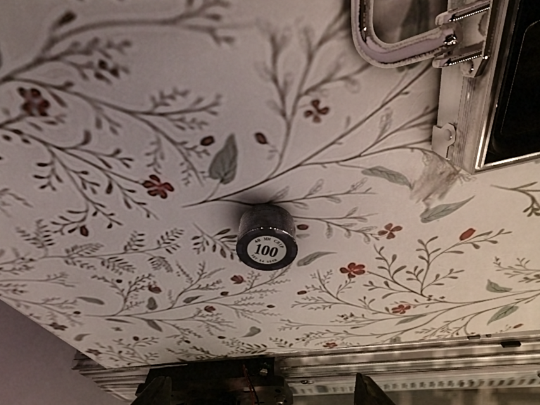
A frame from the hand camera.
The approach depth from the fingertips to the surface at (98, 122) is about eight centimetres.
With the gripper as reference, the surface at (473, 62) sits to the right.
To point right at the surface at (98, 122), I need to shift nine centimetres to the left and nine centimetres up.
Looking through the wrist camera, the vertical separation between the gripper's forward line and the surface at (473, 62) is eleven centimetres up.
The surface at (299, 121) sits twelve centimetres from the gripper's fingertips.
